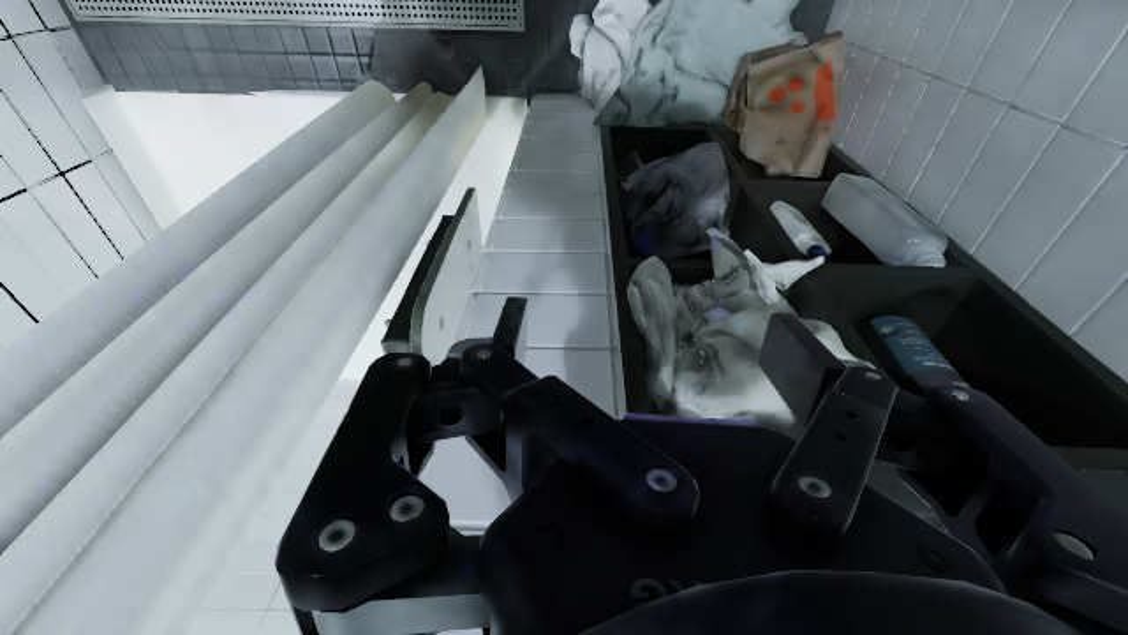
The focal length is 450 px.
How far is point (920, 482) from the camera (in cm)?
11.4
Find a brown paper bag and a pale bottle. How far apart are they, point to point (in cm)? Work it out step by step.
Brown paper bag: at (802, 96), depth ≈ 72.5 cm
Pale bottle: at (889, 219), depth ≈ 57.5 cm
Gap across the image ≈ 23.4 cm
Depth gap = 72.5 - 57.5 = 15.0 cm
Straight-line distance = √(gap across the image² + depth gap²) = √(23.4² + 15.0²) = 27.8 cm
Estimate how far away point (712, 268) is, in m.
0.518
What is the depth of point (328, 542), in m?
0.065
